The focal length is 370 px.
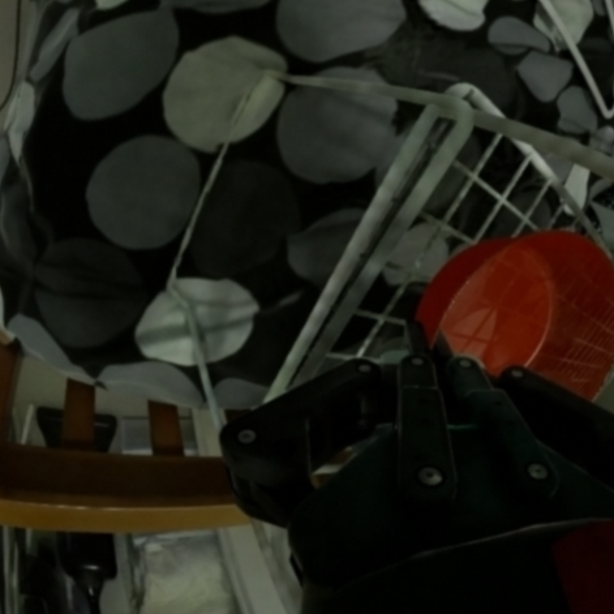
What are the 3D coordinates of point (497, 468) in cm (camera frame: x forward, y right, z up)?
(7.5, 4.5, -3.9)

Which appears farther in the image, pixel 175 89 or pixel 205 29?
pixel 175 89

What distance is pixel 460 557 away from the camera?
36 millimetres

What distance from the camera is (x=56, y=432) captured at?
52.39 inches

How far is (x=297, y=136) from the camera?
261 millimetres

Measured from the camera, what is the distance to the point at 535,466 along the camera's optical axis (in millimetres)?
66

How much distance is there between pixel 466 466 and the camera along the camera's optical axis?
7.8cm

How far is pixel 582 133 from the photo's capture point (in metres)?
0.32

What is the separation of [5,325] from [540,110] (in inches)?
23.01

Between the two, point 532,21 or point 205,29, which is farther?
point 532,21

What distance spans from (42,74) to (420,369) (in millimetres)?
351

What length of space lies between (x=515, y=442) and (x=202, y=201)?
282 mm

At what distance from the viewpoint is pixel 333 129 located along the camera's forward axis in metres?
0.26

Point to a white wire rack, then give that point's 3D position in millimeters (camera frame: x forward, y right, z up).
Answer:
(447, 155), at (112, 46, 52)

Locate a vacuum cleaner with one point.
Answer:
(74,555)

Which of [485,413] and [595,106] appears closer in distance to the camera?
[485,413]

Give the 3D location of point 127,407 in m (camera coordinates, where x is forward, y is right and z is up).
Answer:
(1.512, -0.824, -0.435)

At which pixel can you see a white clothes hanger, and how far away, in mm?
(601, 104), 286 mm

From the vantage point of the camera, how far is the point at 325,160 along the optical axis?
0.875ft

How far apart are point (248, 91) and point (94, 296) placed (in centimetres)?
20.5
